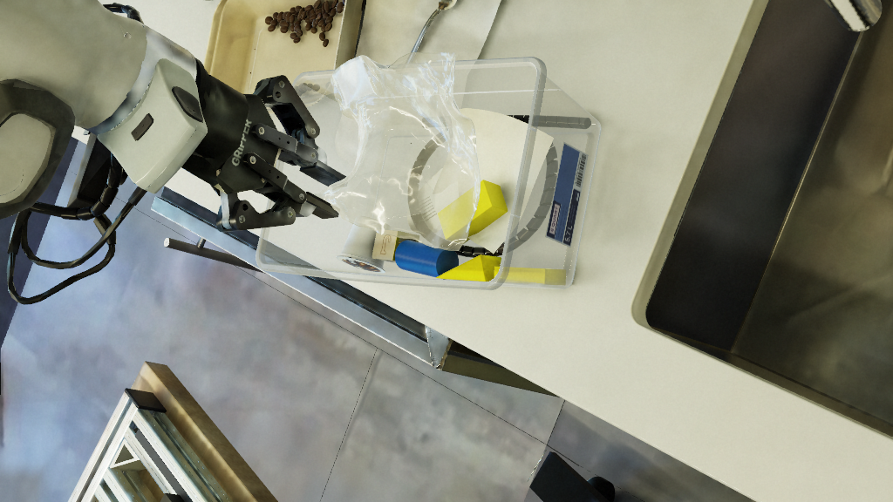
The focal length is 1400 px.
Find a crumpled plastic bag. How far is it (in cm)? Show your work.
Pixel: (400, 110)
Endpoints: (390, 235), (417, 52)
Span in the image = √((417 - 390)² + (235 - 52)²) = 185 px
Actual span ≈ 14.7 cm
Depth = focal length × actual span / span in the image = 1400 × 14.7 / 185 = 111.2 cm
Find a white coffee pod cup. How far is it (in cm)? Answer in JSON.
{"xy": [364, 243], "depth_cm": 135.6}
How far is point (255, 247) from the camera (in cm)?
162.9
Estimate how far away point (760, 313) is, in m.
1.272
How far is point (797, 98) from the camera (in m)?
1.231
